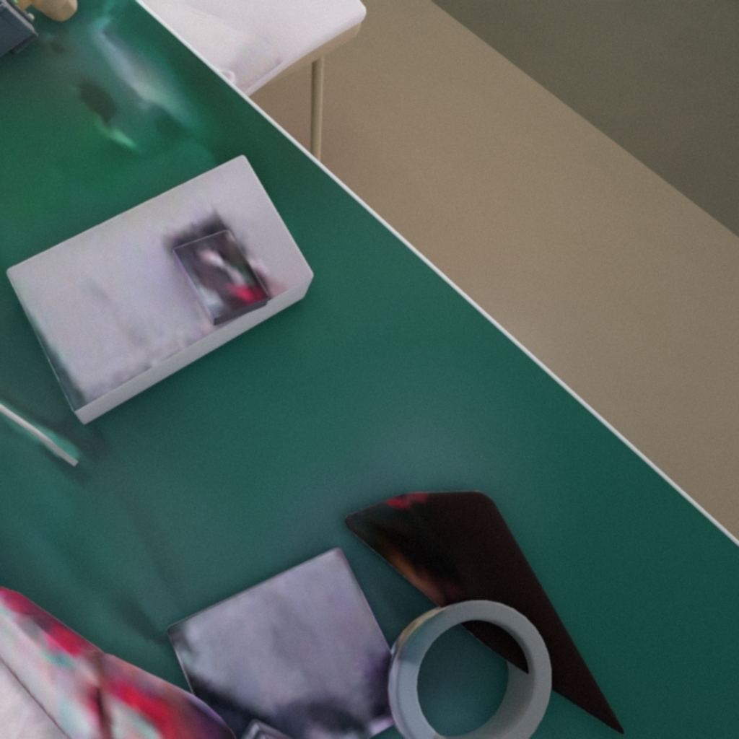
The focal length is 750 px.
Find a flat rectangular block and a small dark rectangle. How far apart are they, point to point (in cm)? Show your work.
Flat rectangular block: at (112, 322), depth ≈ 52.4 cm
Small dark rectangle: at (224, 296), depth ≈ 52.8 cm
Offset across the image ≈ 8.0 cm
Depth offset = 52.8 - 52.4 = 0.4 cm
Distance = sqrt(offset across the image^2 + depth offset^2) = sqrt(8.0^2 + 0.4^2) = 8.0 cm
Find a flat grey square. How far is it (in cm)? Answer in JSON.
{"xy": [281, 630], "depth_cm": 51.1}
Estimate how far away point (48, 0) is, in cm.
62.1
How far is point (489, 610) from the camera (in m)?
0.507
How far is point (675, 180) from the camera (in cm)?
172.3
